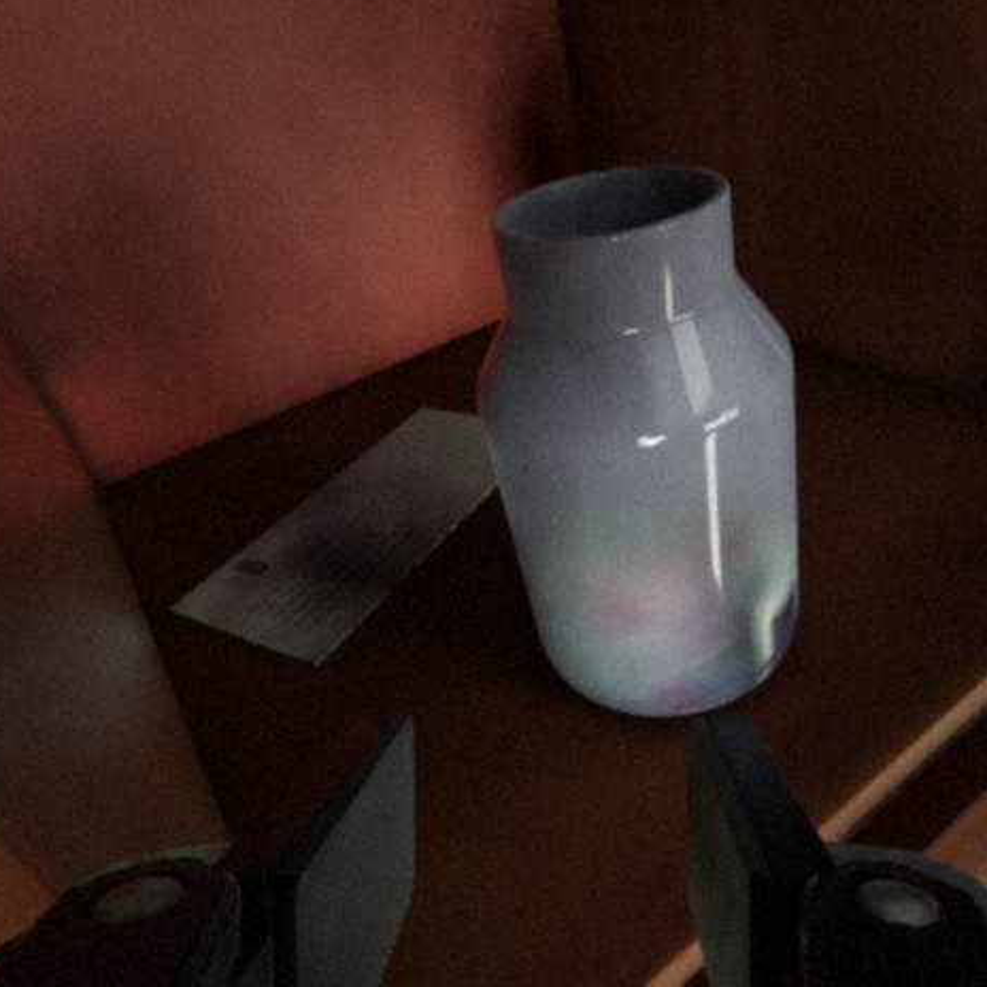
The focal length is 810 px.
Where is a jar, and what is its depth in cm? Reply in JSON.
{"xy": [645, 458], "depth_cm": 19.2}
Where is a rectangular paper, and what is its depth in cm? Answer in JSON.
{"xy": [405, 498], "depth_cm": 37.1}
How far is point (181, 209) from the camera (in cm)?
40.5
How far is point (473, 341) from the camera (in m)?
0.512
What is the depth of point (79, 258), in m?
0.387
